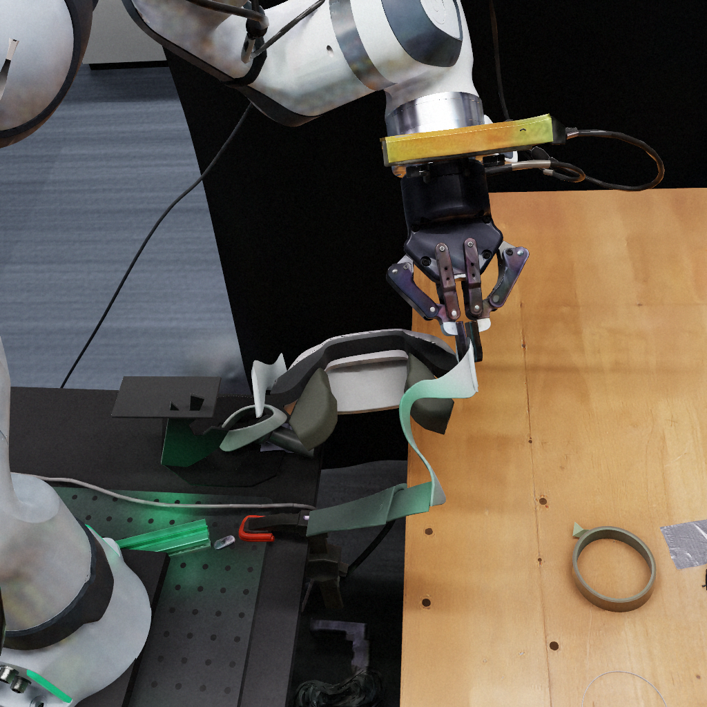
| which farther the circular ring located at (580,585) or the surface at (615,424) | the surface at (615,424) |
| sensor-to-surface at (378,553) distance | 70.8 inches |
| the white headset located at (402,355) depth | 30.9 inches |
